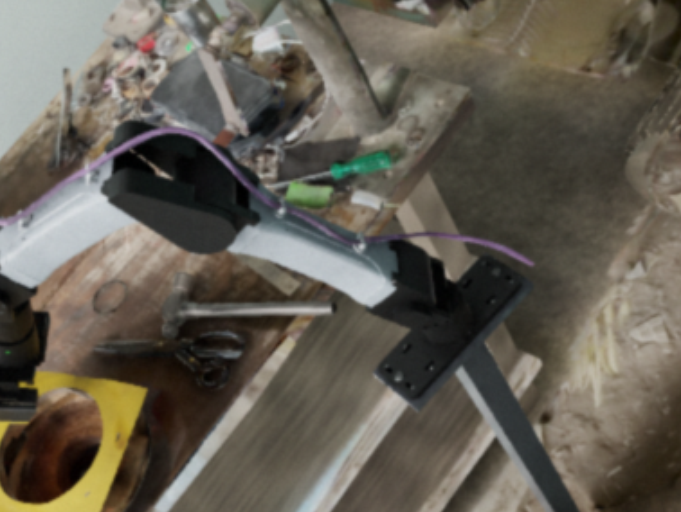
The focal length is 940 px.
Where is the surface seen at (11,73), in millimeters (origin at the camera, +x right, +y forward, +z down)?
(-843, 2469, -465)

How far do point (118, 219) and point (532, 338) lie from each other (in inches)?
58.80

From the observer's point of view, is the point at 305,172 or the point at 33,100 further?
the point at 33,100

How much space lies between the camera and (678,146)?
209.0cm

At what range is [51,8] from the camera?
2490 mm

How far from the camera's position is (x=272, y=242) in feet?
3.107

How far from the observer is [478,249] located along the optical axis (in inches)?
95.57

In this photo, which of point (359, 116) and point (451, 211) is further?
point (451, 211)

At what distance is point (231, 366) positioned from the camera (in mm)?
1266

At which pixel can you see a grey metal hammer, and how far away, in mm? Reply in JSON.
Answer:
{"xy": [179, 312], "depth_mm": 1324}

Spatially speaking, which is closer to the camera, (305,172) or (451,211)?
(305,172)

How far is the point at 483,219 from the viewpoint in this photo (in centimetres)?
247.5

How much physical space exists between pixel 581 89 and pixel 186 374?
167.5 cm

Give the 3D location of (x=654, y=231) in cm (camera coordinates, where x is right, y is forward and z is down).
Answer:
(75.5, 225.6, -5.6)

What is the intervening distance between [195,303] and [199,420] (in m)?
0.176

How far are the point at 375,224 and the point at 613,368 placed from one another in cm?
100.6

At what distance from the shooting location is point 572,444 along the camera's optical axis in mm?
2025

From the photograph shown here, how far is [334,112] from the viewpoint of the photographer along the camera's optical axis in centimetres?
146.1
